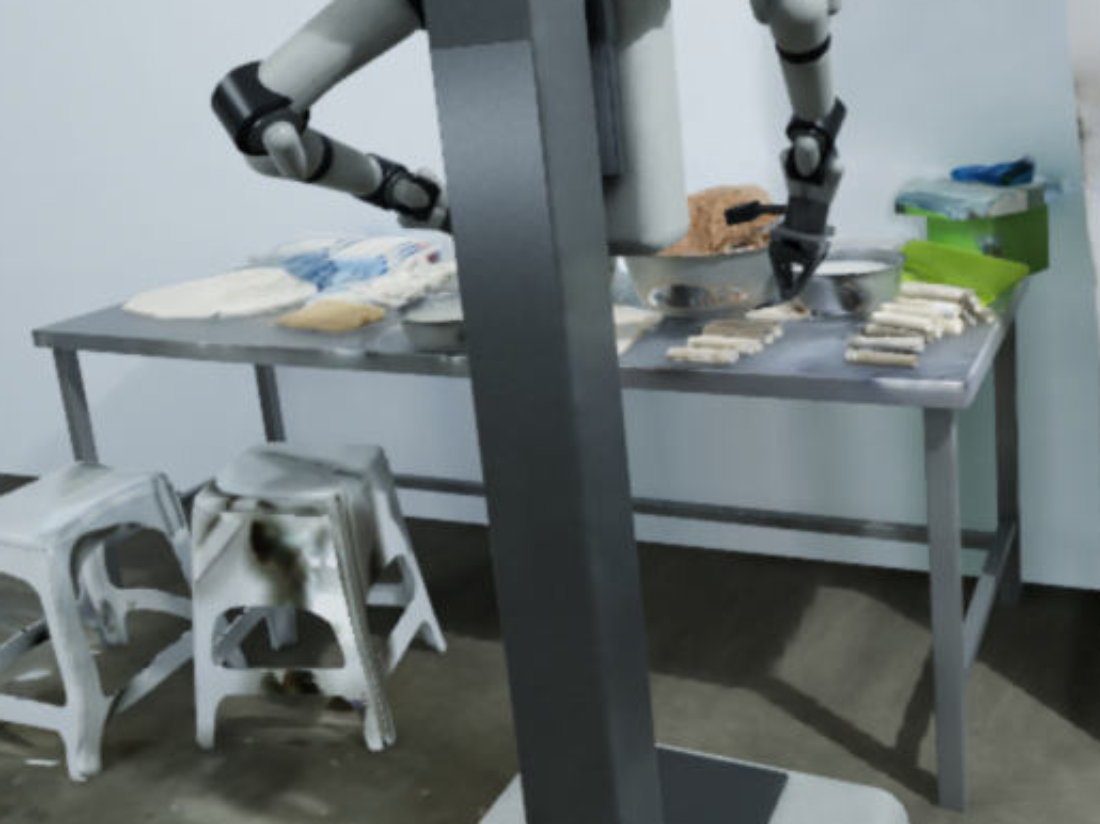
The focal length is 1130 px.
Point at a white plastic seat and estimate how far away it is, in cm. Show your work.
Location: (332, 558)
Endpoints: (319, 444), (319, 695)
Span in the image = 695 − 444 = 251 px
Actual span ≈ 41.6 cm
Depth = focal length × actual span / span in the image = 1130 × 41.6 / 251 = 187.3 cm
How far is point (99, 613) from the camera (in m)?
2.204
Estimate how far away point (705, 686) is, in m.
1.915
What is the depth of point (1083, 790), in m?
1.574
